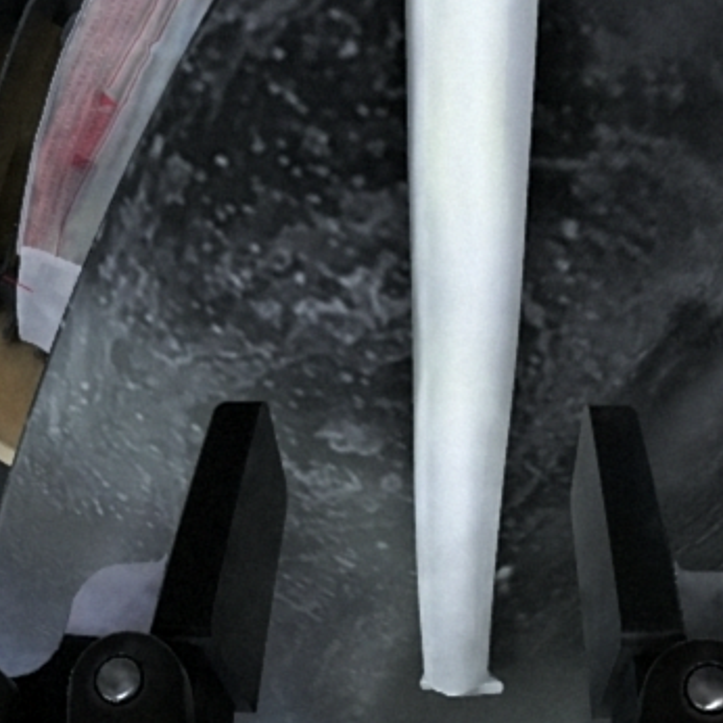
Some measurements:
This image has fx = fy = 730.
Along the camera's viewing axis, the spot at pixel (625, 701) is 6.9cm out.
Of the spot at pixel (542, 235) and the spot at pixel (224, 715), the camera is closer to the spot at pixel (224, 715).
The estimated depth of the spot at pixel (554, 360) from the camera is 12.5cm.
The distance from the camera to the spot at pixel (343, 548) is 16.5cm.
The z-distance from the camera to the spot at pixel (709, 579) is 7.2cm.
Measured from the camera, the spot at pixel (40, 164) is 22.8cm away.
